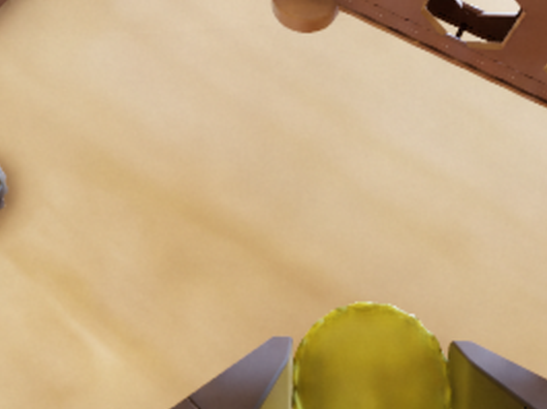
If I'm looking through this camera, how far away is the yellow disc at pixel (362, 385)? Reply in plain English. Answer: Around 0.102 m.
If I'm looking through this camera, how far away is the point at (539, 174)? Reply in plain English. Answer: Around 0.181 m.
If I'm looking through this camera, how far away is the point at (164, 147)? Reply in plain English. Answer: Around 0.183 m.
